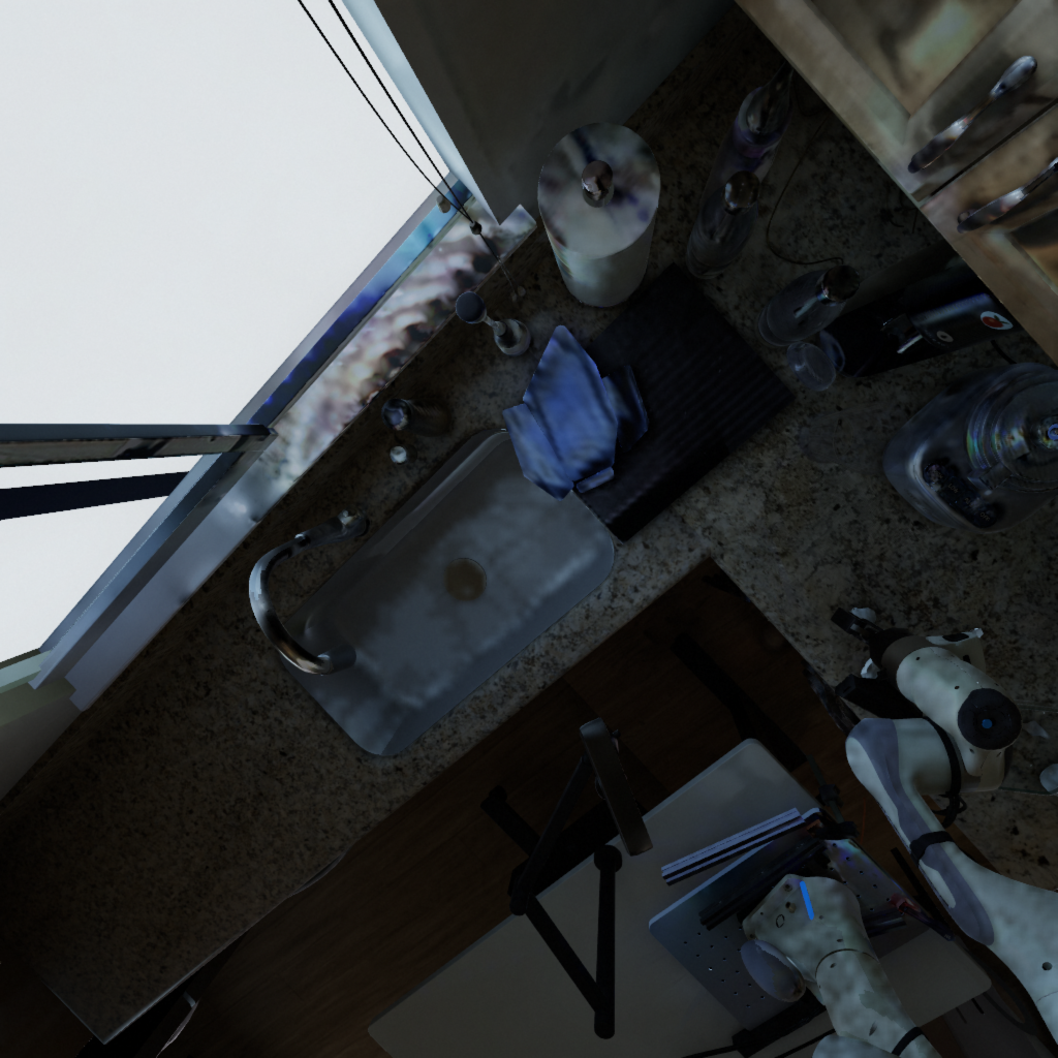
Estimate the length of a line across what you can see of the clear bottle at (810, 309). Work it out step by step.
Physical span: about 8.0 cm
Opposite edges: (790, 282), (824, 327)
Span in pixels = sqrt((824 - 790)^2 + (327 - 282)^2) = 56 px
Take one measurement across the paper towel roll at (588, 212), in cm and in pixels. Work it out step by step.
Physical span: about 14.9 cm
Opposite edges: (538, 204), (654, 224)
Span in pixels = sqrt((654 - 538)^2 + (224 - 204)^2) = 118 px
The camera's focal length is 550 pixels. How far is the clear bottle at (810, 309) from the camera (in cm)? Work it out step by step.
Distance from the camera = focal length * physical span / span in pixels = 550 * 8.0 / 56 = 78.6 cm
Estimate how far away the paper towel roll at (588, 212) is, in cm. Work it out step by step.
Distance from the camera = focal length * physical span / span in pixels = 550 * 14.9 / 118 = 69.4 cm
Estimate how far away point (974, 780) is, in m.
0.70
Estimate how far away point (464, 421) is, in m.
1.07
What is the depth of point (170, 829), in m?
1.36
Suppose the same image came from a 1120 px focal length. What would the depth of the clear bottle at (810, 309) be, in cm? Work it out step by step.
Distance from the camera = focal length * physical span / span in pixels = 1120 * 8.0 / 56 = 160.0 cm
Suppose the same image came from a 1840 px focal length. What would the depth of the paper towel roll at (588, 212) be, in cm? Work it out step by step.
Distance from the camera = focal length * physical span / span in pixels = 1840 * 14.9 / 118 = 232.3 cm
